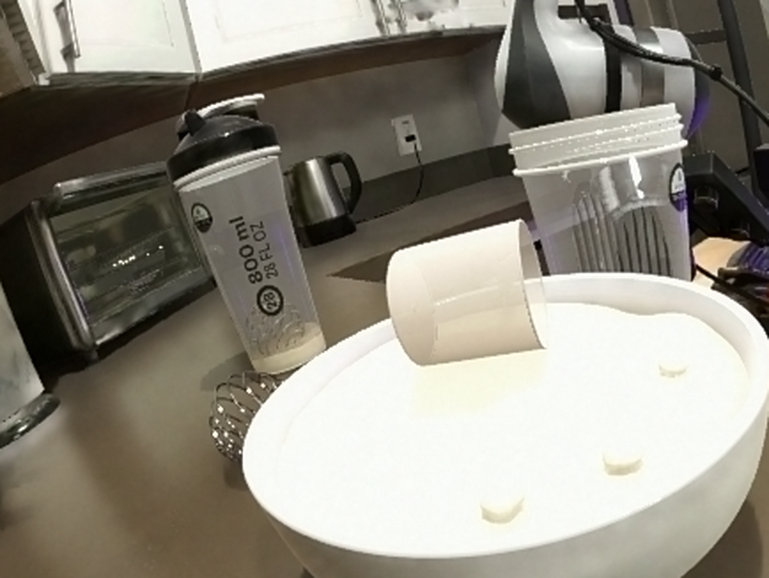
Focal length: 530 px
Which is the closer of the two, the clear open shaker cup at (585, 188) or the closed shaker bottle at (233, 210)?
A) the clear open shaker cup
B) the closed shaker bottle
A)
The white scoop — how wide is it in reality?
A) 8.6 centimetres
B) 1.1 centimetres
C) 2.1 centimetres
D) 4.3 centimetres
D)
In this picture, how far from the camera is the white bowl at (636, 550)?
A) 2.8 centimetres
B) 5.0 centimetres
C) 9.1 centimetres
C)
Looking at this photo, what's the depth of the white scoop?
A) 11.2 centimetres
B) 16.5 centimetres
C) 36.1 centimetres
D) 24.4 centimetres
B)
